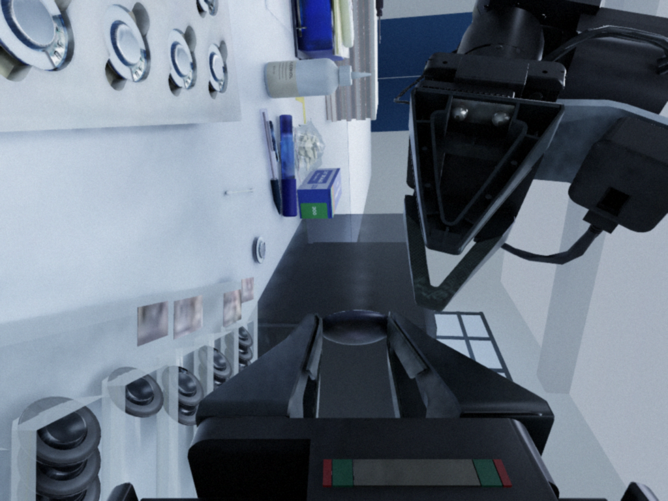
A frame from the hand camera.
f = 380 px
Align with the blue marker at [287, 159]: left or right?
left
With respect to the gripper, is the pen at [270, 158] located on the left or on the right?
left
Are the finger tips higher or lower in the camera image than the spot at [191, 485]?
higher
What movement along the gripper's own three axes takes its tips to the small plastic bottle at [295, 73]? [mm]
left: 55, then up: 95, then forward: 371
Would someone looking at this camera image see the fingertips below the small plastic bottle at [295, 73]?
yes
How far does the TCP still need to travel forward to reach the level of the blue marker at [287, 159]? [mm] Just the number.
396
